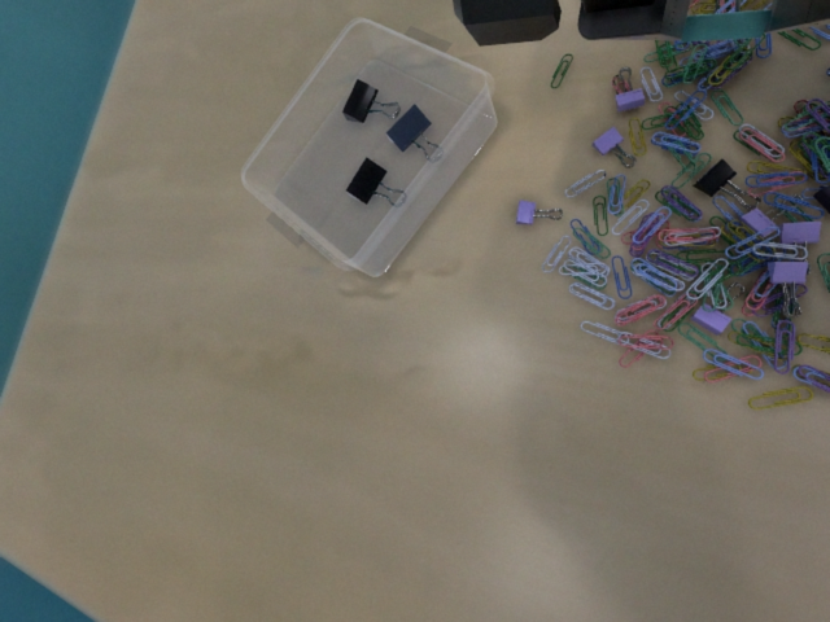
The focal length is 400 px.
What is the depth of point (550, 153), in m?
0.290
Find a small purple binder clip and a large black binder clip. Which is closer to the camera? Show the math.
Small purple binder clip: pixel (523, 213), depth ≈ 28.2 cm
Large black binder clip: pixel (359, 97), depth ≈ 34.8 cm
Comparison: 28.2 < 34.8
Closer: small purple binder clip
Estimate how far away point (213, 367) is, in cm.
35.9
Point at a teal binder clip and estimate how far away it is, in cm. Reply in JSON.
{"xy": [719, 30], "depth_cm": 18.6}
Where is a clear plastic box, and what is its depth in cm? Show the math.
Position in the image: (366, 237)
Edges: (292, 243), (448, 41)
Size in the image = √((448 − 292)² + (243 − 41)²) = 255 px
Actual size ≈ 18.9 cm
Depth = focal length × actual size / size in the image = 400 × 18.9 / 255 = 29.6 cm
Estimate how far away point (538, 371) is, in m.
0.262
